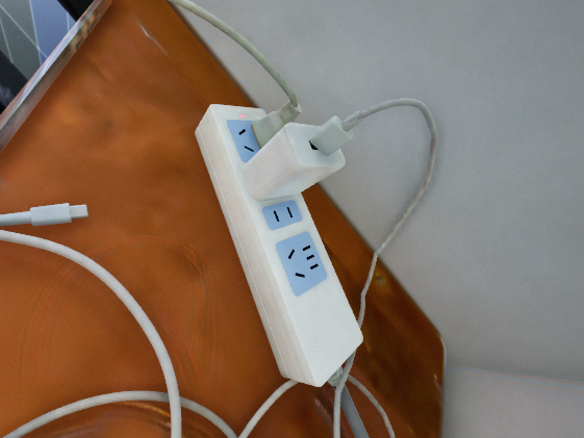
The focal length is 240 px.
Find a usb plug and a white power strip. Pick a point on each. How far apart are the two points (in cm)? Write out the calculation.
Usb plug: at (333, 134), depth ≈ 11.8 cm
White power strip: at (308, 306), depth ≈ 14.3 cm
Gap in the image plane ≈ 9.6 cm
Depth gap = 14.3 − 11.8 = 2.5 cm
Straight-line distance = √(gap in the image plane² + depth gap²) = √(9.6² + 2.5²) = 9.9 cm
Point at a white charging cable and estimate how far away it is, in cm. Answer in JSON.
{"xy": [138, 316], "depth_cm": 10.5}
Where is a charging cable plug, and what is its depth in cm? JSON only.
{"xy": [79, 211], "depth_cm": 12.3}
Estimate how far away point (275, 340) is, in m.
0.149
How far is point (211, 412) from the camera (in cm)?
12.0
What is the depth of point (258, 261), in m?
0.148
